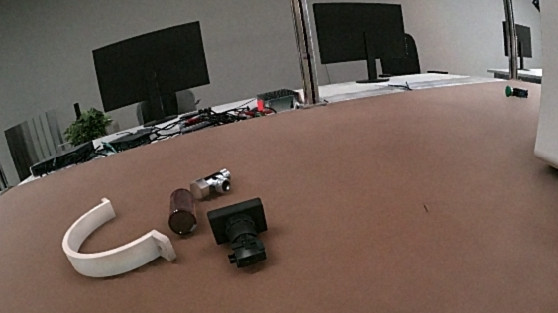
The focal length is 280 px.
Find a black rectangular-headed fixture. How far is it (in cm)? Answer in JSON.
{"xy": [240, 225], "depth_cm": 23.4}
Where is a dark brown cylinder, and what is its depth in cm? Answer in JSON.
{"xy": [178, 205], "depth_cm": 27.4}
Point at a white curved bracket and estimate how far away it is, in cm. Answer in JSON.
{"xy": [146, 244], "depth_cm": 23.1}
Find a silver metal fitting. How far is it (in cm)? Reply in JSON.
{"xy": [223, 179], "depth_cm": 35.2}
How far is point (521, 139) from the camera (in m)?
0.39
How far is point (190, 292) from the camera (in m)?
0.20
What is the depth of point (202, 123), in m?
0.85
